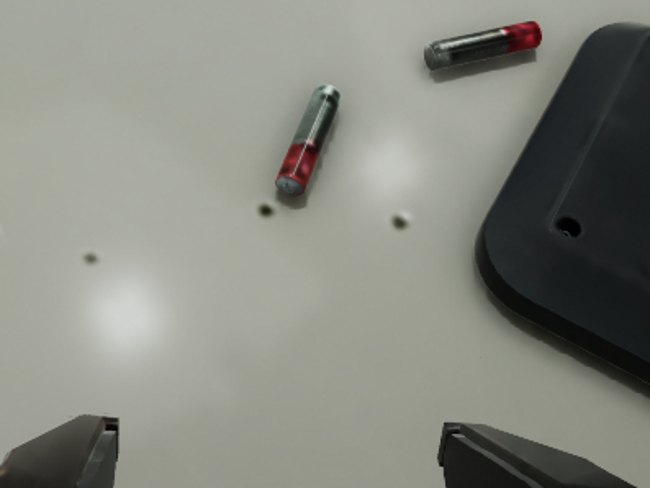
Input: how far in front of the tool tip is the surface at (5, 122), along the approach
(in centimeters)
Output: 20 centimeters.
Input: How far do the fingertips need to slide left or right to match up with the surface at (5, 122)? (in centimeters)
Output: 8 centimeters to the left.
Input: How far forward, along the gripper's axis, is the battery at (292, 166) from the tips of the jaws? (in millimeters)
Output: 184 millimeters.
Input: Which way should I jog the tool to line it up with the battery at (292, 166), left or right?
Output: Right.
